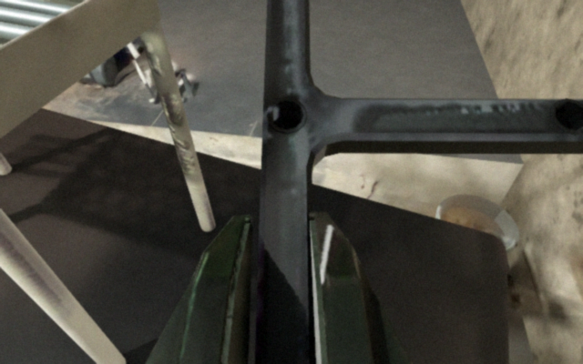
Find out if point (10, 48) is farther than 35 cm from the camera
no
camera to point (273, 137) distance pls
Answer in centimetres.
10.6 cm.
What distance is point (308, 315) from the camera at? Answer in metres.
Its depth is about 0.089 m.
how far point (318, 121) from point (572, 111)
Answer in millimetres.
Just about 76 mm.
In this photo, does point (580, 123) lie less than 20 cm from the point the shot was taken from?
yes
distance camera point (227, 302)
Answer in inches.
2.7 in.
